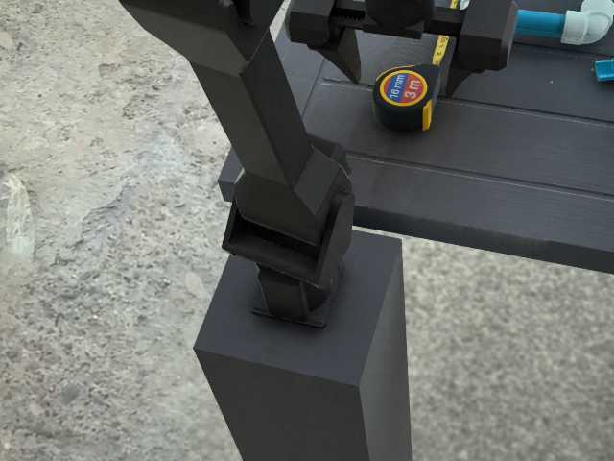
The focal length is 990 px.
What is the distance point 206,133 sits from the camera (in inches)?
72.15

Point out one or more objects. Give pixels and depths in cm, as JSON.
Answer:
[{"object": "tape measure", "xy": [406, 93], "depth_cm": 88.7}]

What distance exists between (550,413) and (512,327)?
0.153m

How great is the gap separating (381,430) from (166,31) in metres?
0.535

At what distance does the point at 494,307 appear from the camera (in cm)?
160.8

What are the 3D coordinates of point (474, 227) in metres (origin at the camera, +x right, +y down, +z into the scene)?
(0.142, -0.003, 0.843)

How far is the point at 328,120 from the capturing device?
92.3 centimetres

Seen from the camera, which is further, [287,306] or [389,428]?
[389,428]

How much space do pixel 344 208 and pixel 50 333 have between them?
102.3 cm

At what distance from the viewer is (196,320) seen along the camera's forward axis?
162.2 cm

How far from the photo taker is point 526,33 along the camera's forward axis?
0.935 m

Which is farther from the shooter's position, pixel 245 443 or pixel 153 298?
pixel 153 298

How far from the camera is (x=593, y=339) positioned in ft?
5.147

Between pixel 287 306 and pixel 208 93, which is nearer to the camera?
pixel 208 93

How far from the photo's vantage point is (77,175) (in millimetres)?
1804

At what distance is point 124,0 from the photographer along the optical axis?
508 millimetres

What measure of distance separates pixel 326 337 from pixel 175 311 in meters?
0.865

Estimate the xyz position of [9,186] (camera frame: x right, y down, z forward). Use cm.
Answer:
(-54.1, -7.9, 180.5)
